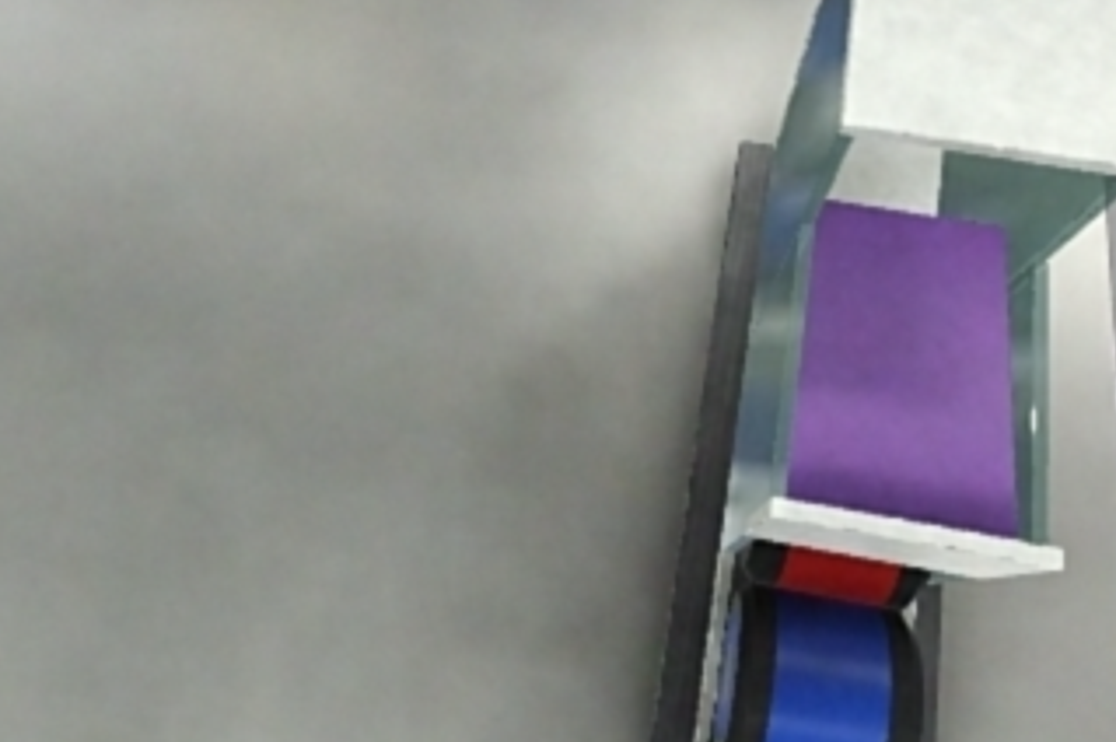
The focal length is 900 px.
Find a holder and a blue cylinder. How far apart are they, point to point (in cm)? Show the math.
Holder: pixel (1037, 1), depth ≈ 13.9 cm
Blue cylinder: pixel (823, 666), depth ≈ 17.2 cm
Offset in the image plane ≈ 12.1 cm
Depth offset = 17.2 − 13.9 = 3.3 cm
Distance = √(offset in the image plane² + depth offset²) = √(12.1² + 3.3²) = 12.5 cm
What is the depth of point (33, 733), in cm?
21.5
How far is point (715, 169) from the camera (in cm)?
27.0
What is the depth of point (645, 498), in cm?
23.5
